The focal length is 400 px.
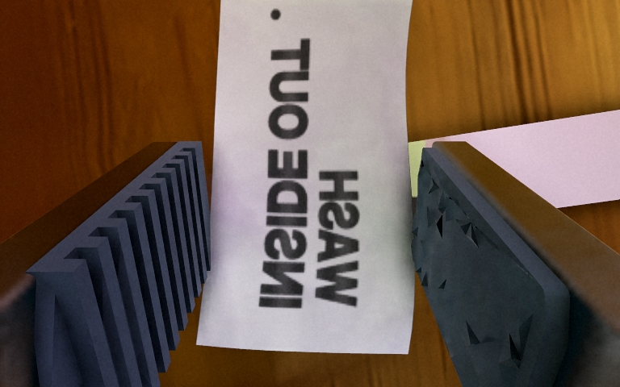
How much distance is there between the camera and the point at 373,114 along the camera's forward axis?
0.251ft

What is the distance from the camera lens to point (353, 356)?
0.13 m

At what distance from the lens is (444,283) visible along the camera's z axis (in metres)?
0.06

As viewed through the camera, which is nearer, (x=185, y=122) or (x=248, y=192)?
(x=248, y=192)

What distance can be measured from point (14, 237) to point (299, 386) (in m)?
0.12

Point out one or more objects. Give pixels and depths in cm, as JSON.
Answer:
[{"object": "white tag", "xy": [322, 101], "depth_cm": 7.7}]

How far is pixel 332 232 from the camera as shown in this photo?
7.6 cm

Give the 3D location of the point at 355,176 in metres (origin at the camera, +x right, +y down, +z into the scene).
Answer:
(0.009, -0.003, 0.076)

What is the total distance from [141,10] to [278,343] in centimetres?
11.8

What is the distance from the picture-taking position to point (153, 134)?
5.35 inches

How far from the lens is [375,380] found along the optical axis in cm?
13.4

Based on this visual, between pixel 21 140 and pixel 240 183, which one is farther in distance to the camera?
pixel 21 140

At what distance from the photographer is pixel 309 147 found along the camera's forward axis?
0.253 feet

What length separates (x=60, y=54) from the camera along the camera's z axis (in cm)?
13.7

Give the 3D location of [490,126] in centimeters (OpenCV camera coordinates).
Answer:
(5.7, -2.1, 12.8)

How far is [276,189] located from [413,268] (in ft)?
0.10

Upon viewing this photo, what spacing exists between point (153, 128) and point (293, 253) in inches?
3.31

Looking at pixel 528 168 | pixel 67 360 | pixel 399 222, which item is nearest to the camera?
pixel 67 360
